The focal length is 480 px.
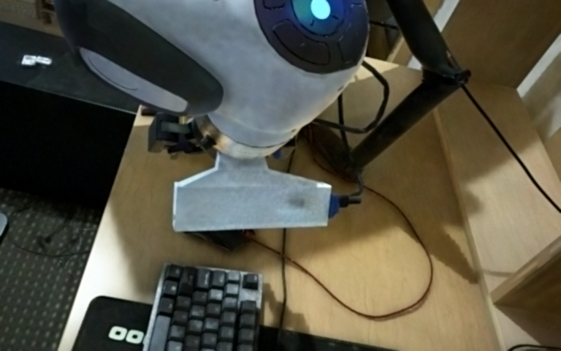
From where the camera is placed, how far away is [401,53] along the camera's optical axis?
6.214ft

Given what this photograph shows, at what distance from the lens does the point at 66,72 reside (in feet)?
4.20

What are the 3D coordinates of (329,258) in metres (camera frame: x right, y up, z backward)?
(0.073, -0.125, -0.720)

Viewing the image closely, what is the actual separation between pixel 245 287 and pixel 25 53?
1.04 meters

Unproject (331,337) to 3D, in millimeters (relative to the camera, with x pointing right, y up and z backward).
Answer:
(68, -216, -639)

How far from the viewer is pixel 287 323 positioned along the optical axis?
2.088ft

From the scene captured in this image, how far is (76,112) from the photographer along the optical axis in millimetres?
1263

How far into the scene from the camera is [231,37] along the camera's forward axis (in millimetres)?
245

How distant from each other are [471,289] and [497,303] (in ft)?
0.15

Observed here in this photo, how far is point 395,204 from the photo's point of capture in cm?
82.8

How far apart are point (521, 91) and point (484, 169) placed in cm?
39.2

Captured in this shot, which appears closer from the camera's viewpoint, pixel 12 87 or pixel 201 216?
pixel 201 216

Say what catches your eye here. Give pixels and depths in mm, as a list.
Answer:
- black cable (281, 323): 626 mm

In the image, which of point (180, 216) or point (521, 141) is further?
point (521, 141)

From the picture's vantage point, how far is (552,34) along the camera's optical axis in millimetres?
1045

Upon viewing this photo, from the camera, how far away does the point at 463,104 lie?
3.458 ft

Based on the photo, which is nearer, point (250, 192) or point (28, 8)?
point (250, 192)

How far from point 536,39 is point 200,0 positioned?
1034mm
